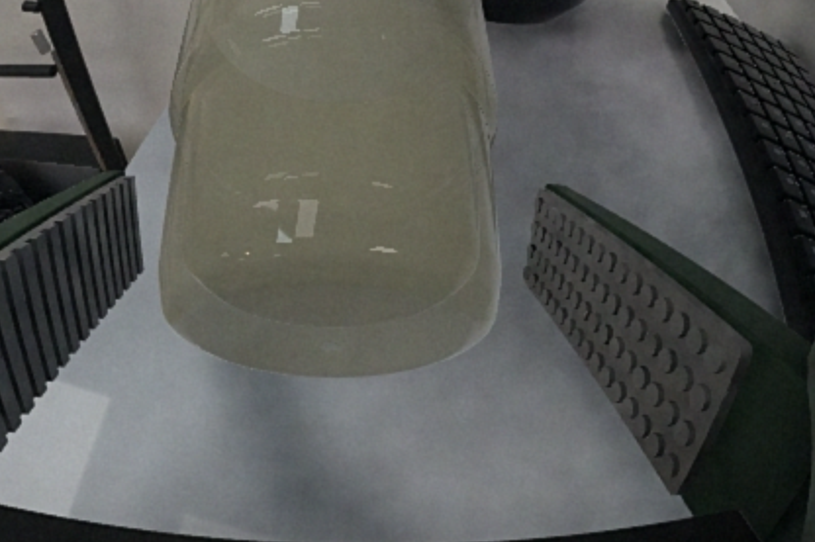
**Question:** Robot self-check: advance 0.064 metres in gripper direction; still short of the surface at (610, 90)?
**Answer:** Yes

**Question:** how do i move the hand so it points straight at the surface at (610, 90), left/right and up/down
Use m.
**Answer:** right: 0.12; up: 0.03

